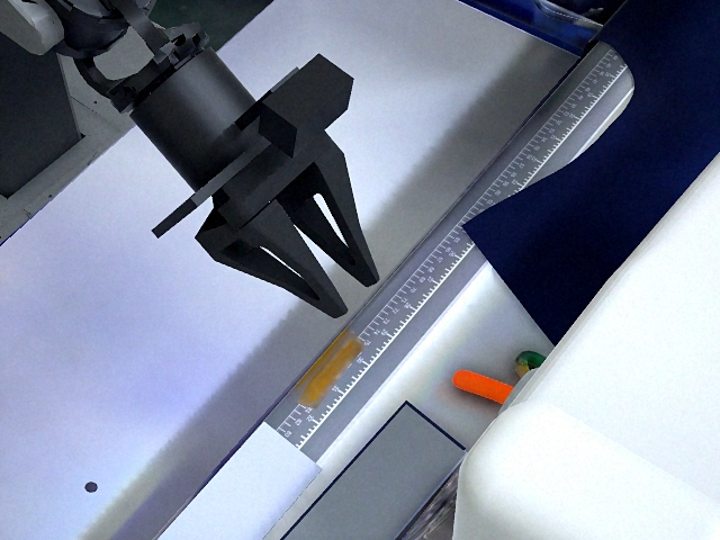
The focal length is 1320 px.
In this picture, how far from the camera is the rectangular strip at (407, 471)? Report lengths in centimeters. Approximately 76.0 centimeters
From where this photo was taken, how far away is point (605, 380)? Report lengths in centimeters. Approximately 53.3 centimeters
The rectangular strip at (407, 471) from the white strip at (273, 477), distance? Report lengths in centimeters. Approximately 7.7 centimeters
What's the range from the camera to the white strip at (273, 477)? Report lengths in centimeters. Approximately 76.1 centimeters
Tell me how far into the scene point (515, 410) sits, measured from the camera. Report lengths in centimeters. Approximately 51.7 centimeters
